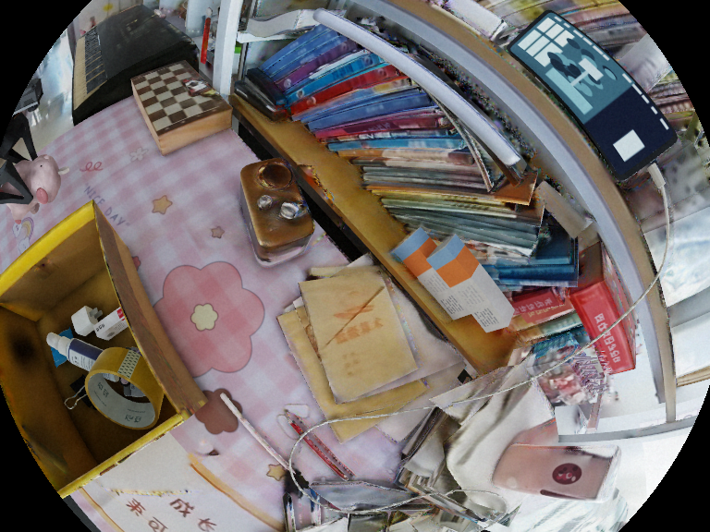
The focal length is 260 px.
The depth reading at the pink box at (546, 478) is 16.1 cm.
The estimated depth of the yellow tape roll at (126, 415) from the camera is 16.8 cm.
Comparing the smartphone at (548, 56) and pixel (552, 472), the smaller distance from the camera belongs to the smartphone at (548, 56).
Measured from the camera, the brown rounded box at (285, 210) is 29.9 cm away.
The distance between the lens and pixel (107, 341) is 20.4 cm.
